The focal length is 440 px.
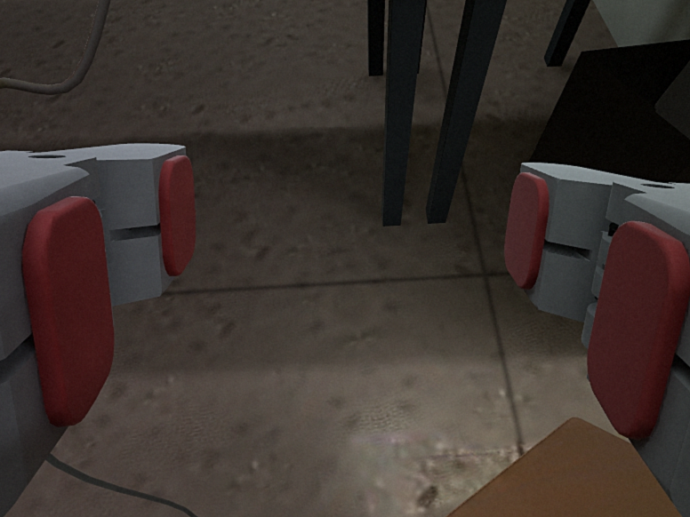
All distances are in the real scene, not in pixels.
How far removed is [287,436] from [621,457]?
538mm

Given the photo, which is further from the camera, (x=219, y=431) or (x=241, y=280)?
(x=241, y=280)

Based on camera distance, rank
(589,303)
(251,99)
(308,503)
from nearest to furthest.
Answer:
1. (589,303)
2. (308,503)
3. (251,99)

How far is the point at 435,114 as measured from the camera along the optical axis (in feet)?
3.643

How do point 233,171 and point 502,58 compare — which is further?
point 502,58

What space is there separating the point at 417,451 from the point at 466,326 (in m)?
0.244

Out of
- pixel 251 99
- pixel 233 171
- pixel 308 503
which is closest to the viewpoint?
pixel 308 503

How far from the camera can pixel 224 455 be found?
2.542 feet

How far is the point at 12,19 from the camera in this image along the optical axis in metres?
1.382

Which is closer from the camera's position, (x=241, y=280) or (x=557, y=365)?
(x=557, y=365)

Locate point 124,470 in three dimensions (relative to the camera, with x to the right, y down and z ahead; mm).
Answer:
(-367, 354, 774)

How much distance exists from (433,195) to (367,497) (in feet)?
1.799

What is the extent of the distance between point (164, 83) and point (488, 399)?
114.0 centimetres

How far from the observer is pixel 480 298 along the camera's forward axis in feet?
2.872

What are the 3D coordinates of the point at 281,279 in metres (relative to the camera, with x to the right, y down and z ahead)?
(-0.130, 0.042, 0.919)

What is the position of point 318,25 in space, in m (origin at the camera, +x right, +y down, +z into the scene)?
(-0.079, -0.714, 1.302)

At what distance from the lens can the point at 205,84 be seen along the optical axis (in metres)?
1.203

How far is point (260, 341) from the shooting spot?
0.861 metres

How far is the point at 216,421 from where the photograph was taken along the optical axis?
0.800 meters

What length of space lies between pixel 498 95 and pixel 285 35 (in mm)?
650

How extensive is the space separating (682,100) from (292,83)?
3.020 feet

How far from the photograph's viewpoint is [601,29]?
1233mm

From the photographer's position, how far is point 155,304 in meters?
0.910
